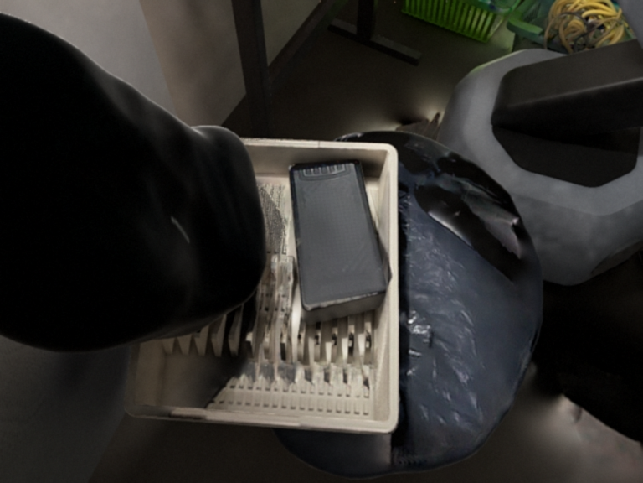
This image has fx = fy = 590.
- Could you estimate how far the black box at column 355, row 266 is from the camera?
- I'd estimate 0.89 m.
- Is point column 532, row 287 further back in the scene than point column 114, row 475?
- no
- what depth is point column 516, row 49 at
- Around 1.70 m.
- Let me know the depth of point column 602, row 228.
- Looks like 1.23 m.
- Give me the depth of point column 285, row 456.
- 1.27 m or so.
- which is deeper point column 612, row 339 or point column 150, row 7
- Farther: point column 612, row 339
